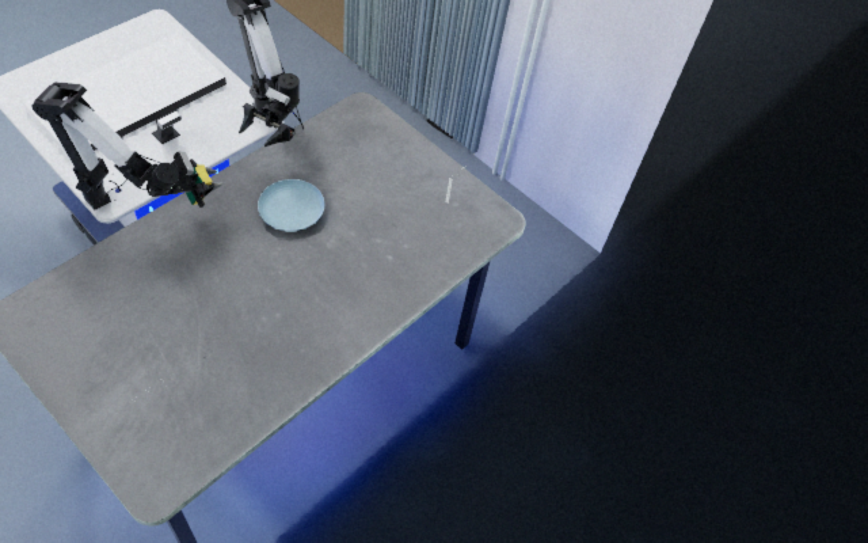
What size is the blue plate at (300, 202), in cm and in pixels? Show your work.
True size: about 19.5 cm
Edges: (257, 205), (324, 205)
Size in pixels = 324 - 257 = 67 px
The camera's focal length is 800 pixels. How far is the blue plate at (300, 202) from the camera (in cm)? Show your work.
Depth = focal length * true size / size in pixels = 800 * 19.5 / 67 = 232.8 cm
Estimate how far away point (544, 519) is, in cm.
268.3
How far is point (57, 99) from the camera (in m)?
1.965
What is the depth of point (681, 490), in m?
2.788
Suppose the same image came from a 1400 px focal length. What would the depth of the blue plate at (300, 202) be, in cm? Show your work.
Depth = focal length * true size / size in pixels = 1400 * 19.5 / 67 = 407.5 cm
